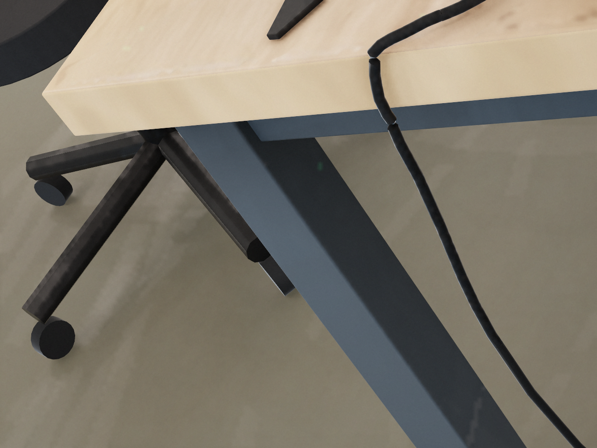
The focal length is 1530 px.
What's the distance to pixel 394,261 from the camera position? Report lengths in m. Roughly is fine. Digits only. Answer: 1.05
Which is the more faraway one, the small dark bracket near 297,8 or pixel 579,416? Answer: pixel 579,416
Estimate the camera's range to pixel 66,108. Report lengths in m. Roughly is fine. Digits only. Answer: 0.92
